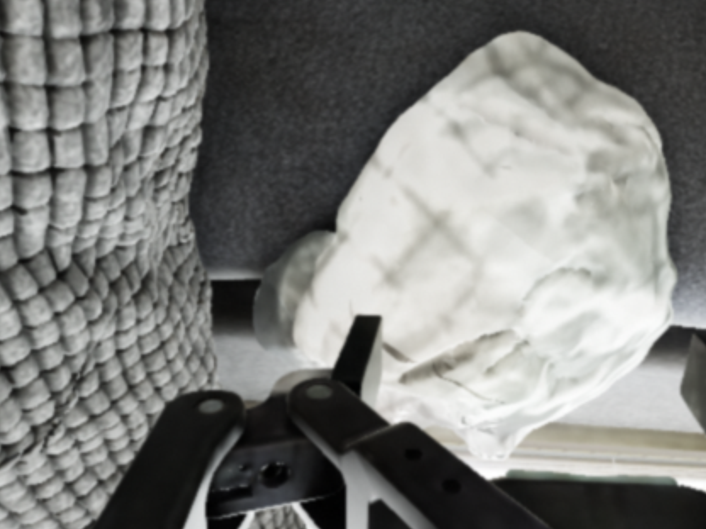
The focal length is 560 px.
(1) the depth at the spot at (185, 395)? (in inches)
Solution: 4.4
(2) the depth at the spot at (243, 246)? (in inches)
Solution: 13.1
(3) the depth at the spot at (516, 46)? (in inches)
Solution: 10.0
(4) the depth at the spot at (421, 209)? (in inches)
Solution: 9.3
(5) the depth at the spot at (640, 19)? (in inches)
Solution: 11.1
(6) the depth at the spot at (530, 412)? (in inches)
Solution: 12.4
